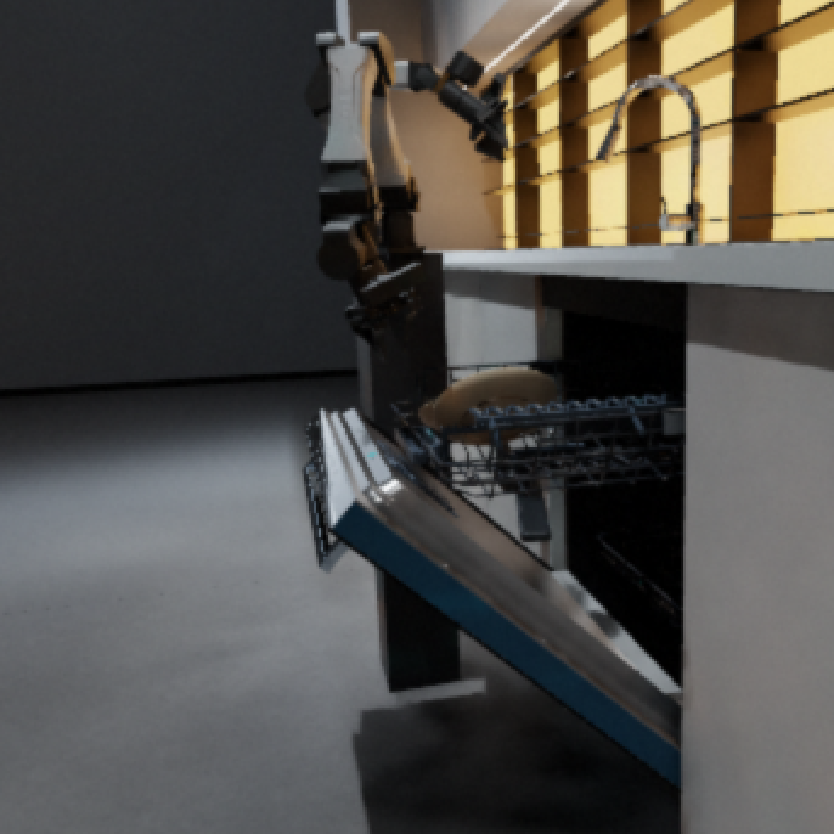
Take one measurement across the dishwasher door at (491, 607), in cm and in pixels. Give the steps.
True span ≈ 61.5 cm
Opposite edges: (307, 464), (680, 754)
Apparent span = sqrt((680 - 307)^2 + (754 - 464)^2) = 472 px
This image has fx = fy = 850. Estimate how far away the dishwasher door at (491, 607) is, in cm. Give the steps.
Depth = focal length * true span / apparent span = 850 * 61.5 / 472 = 110.8 cm
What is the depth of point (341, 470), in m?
1.048
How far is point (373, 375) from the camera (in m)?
1.531
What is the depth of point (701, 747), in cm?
103.6
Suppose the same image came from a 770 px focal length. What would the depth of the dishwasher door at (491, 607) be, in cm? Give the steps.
Depth = focal length * true span / apparent span = 770 * 61.5 / 472 = 100.3 cm
